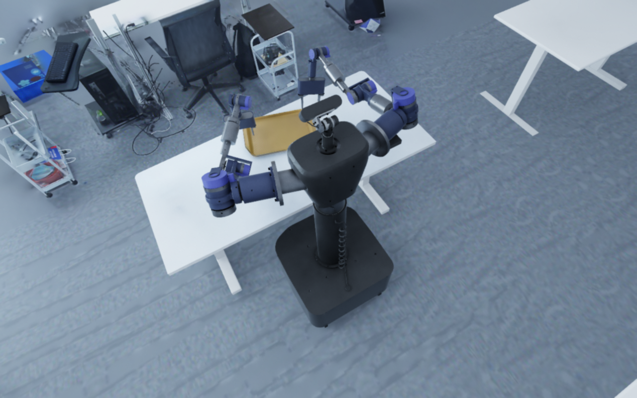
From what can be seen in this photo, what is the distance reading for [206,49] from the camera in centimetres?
299.4

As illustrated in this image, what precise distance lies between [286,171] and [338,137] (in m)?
0.234

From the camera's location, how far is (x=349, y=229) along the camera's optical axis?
2.238m

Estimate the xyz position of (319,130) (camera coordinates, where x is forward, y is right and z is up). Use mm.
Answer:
(1244, 3, 240)

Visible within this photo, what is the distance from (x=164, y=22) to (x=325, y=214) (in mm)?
1985

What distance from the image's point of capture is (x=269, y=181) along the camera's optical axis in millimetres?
1332

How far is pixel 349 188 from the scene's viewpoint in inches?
57.63

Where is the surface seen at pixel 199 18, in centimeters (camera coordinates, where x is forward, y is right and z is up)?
(274.0, -91.3, 138.1)

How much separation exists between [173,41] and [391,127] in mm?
2128

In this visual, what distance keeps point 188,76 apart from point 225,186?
6.929ft

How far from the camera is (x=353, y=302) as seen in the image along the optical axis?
2.103 meters

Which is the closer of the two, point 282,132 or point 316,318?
point 316,318

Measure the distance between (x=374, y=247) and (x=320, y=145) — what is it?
101.4 centimetres

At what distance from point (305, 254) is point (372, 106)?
95.3 cm

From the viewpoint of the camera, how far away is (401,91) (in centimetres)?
151.4

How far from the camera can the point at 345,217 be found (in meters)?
1.727

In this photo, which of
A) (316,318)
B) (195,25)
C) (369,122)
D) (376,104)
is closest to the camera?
(369,122)

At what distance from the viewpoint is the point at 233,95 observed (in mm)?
1765

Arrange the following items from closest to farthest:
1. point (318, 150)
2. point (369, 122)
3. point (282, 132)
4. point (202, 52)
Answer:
point (318, 150)
point (369, 122)
point (282, 132)
point (202, 52)

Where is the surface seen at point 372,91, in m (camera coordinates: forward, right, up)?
(1.849, 0.282, 0.557)

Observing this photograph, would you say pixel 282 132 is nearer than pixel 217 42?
Yes

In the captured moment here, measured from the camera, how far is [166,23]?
2.570 metres

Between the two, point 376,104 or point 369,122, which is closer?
point 369,122
